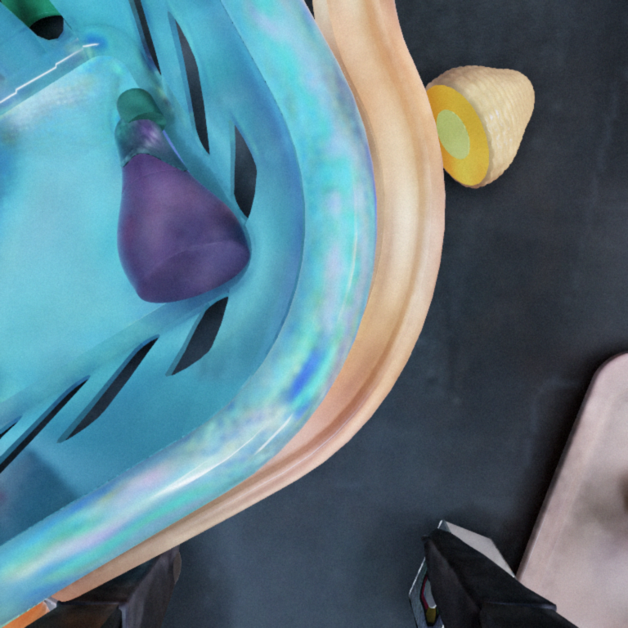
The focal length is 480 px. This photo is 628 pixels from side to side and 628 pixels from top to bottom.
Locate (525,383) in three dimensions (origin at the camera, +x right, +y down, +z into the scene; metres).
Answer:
(0.088, 0.029, 0.200)

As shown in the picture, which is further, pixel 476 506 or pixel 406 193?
pixel 476 506

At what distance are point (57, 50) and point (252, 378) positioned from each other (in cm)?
18.4

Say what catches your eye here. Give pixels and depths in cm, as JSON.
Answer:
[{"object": "purple toy", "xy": [192, 239], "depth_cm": 14.9}]

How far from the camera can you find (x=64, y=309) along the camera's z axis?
196mm

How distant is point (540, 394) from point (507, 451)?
28 millimetres

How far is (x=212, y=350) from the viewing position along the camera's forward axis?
0.373 feet

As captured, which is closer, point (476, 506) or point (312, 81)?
point (312, 81)

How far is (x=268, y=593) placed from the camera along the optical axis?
207 mm

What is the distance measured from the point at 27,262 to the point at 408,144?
0.179 m

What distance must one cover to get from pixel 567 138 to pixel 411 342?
16.7 centimetres

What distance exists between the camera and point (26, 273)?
0.195 meters

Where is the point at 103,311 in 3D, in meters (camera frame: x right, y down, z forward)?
(-0.086, -0.001, 0.196)

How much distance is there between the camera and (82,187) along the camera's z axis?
0.633ft

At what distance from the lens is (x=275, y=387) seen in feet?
0.221

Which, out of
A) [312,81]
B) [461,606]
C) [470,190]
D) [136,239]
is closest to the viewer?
[312,81]

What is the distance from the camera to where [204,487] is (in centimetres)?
6.8

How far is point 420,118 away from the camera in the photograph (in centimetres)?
6.9
